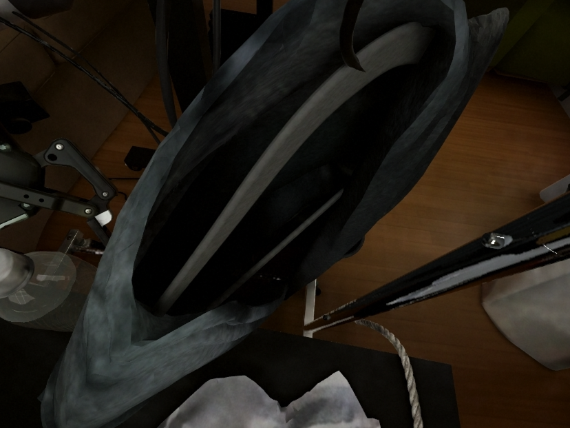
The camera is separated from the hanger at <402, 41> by 8.4 cm.
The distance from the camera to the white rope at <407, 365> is 33.0 cm.
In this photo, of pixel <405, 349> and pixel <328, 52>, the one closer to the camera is pixel <328, 52>.
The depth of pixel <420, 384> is 33.3 cm.
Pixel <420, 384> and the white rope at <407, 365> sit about 3.2 cm from each other.
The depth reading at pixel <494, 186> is 113.6 cm.
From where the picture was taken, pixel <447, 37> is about 8.6 cm away.
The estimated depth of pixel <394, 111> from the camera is 12.4 cm.
